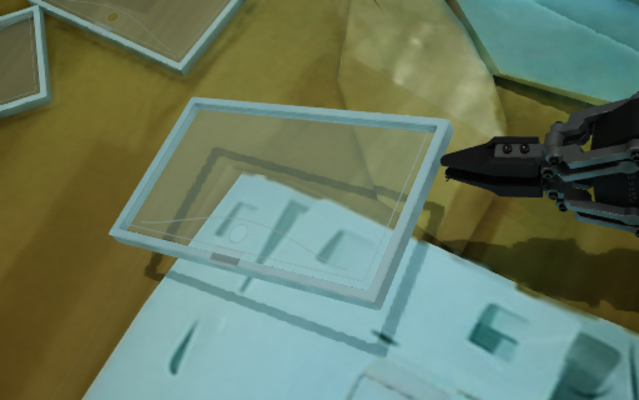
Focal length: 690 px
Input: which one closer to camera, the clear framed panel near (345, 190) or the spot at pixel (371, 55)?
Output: clear framed panel near (345, 190)
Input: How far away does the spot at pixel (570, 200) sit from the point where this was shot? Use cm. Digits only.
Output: 40.7
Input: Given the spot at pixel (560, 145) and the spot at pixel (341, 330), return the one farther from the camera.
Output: spot at pixel (341, 330)
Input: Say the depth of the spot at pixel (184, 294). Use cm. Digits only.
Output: 57.7
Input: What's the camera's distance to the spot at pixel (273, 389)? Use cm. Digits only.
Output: 52.9
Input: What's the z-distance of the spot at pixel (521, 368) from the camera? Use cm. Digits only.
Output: 50.8
